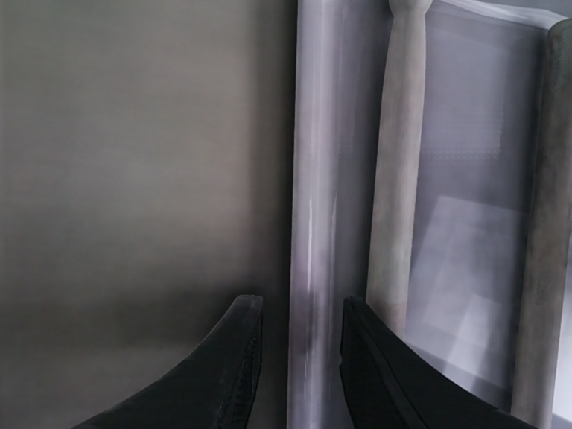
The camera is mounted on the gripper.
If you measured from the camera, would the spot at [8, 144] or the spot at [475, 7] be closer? The spot at [8, 144].
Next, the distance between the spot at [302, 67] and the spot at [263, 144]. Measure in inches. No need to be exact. Approximately 1 in.
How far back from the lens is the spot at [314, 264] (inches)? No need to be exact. Approximately 5 in.
